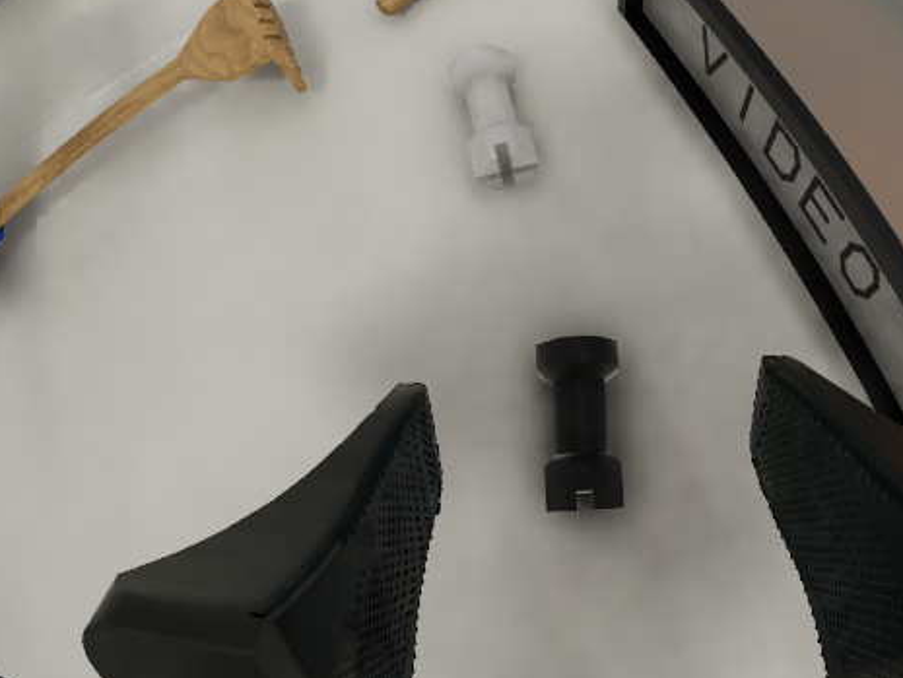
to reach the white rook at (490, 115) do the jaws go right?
No.
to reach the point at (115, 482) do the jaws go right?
No.
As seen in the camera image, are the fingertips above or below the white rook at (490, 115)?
The fingertips appear below the white rook at (490, 115) in the camera image.
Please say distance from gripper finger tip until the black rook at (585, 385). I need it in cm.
Close to 4.9 cm.
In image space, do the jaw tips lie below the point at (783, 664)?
No.
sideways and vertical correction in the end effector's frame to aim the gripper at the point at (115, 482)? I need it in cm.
Shift 15.7 cm left and 6.6 cm down.
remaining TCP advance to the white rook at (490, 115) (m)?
Approx. 0.106 m.
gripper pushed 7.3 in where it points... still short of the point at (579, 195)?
No.
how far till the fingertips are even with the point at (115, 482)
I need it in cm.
3.8 cm forward.
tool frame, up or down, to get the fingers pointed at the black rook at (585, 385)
It's down.
